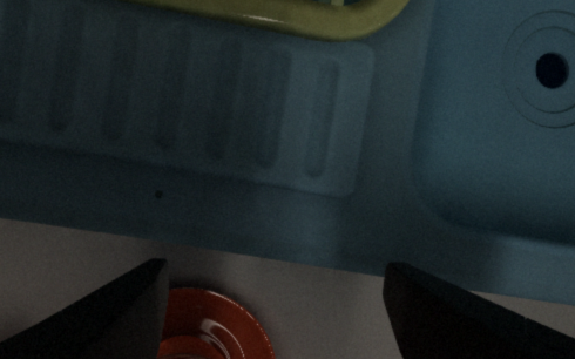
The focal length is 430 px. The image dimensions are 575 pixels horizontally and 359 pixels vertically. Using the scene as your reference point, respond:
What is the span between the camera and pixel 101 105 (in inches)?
4.85

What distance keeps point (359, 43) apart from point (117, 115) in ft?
0.260

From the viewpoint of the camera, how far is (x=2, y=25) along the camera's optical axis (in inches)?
4.61

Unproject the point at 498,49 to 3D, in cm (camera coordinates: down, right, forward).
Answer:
(-6.3, 9.9, 22.2)

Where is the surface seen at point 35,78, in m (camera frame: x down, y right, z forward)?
(-0.030, -0.075, 0.119)

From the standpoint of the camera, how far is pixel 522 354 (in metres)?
0.066

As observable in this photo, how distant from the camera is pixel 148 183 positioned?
0.423 feet

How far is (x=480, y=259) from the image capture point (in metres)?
0.154

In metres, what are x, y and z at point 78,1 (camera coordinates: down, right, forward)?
(-0.053, -0.063, 0.122)

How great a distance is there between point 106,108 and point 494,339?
112 millimetres

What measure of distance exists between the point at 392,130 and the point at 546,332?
84 millimetres

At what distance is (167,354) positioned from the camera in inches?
7.24

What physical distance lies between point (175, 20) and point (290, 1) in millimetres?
35

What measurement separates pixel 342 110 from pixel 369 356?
17.1 cm

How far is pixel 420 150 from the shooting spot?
0.213 meters

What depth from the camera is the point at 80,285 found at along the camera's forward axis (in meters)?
0.218

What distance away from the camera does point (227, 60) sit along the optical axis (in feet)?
0.436

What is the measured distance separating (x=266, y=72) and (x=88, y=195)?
2.64 inches
